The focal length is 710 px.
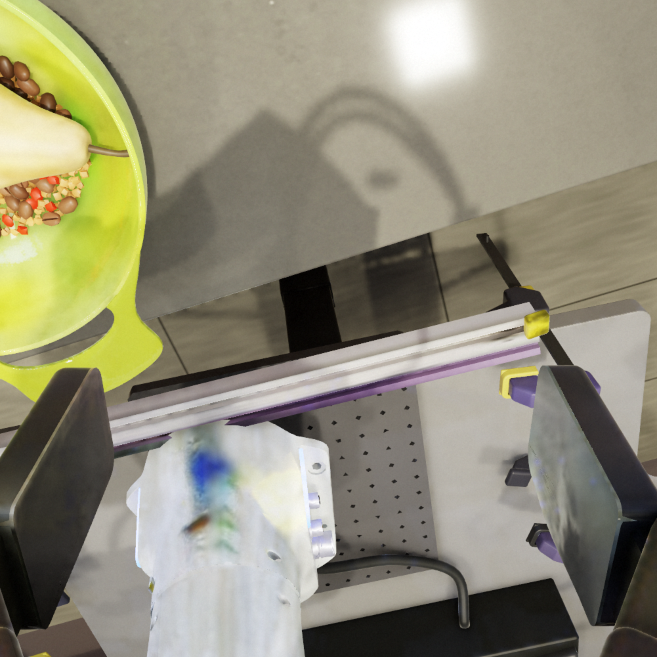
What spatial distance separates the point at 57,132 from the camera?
13.25 inches

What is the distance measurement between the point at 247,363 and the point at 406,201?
11.98 inches

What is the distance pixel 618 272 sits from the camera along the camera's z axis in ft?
5.245

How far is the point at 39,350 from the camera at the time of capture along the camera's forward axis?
47.0cm

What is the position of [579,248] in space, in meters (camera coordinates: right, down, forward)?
(0.547, -0.174, 1.551)

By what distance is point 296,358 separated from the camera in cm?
68.5

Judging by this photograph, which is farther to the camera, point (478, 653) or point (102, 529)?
point (478, 653)

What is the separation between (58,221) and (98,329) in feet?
0.297

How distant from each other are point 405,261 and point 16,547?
1.457 metres

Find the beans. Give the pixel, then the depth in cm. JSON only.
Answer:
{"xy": [7, 196], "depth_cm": 39.8}

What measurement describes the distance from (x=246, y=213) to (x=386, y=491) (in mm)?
459

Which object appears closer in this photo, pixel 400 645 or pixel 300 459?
pixel 300 459

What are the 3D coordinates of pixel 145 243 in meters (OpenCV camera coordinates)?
(-0.112, -0.052, 0.435)

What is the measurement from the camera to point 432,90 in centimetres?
40.1

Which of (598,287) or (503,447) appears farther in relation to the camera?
(598,287)

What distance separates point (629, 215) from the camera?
4.982 ft

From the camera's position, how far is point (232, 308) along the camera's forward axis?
154.2 cm

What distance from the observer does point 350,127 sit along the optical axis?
0.408 m
